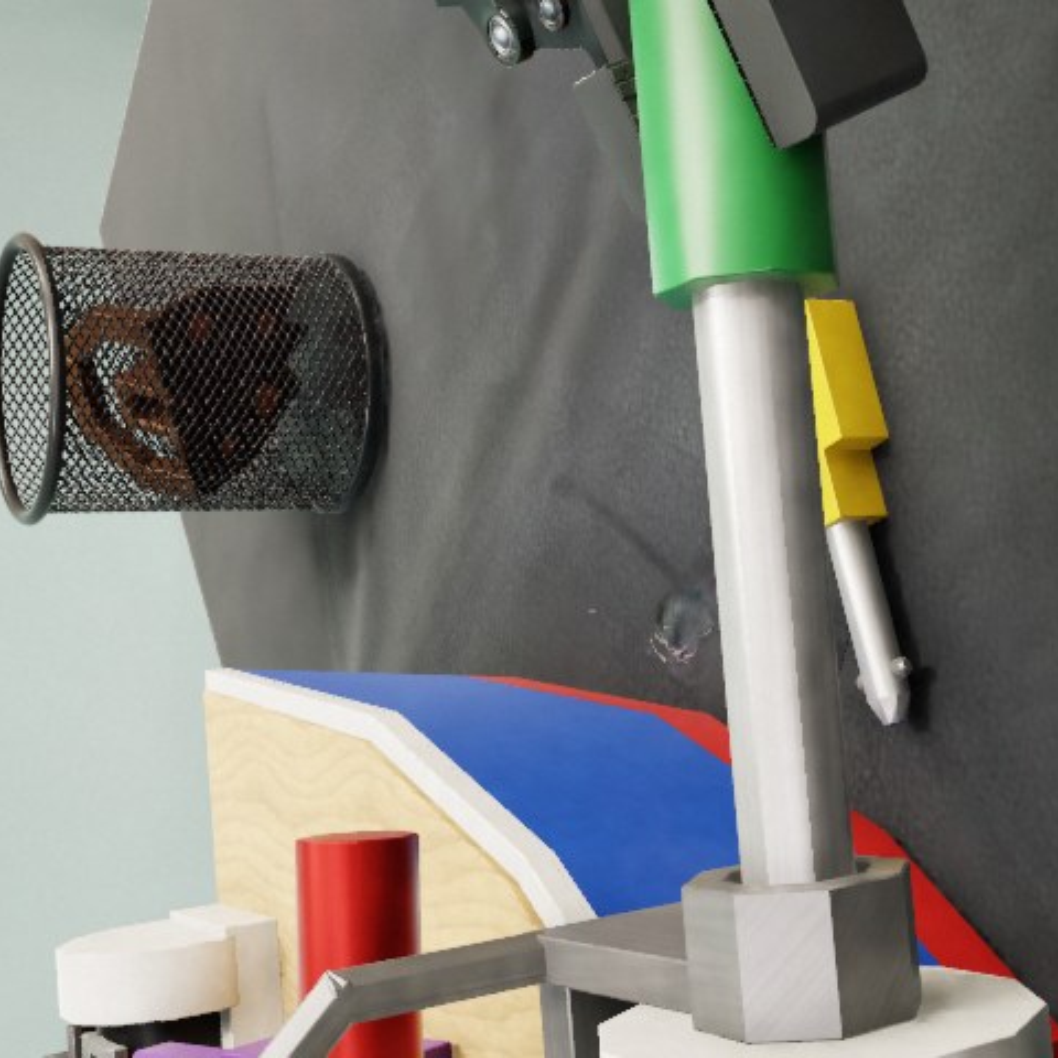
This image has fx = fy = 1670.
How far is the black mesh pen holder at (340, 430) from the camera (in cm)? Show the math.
Physical size ≈ 7.8 cm
Opposite edges: (186, 251), (186, 510)
Size in pixels = 510 - 251 = 259 px
Distance = focal length × physical size / size in pixels = 1670 × 7.8 / 259 = 50.3 cm
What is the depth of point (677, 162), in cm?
18.0
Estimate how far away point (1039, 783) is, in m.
0.292
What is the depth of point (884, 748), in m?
0.326
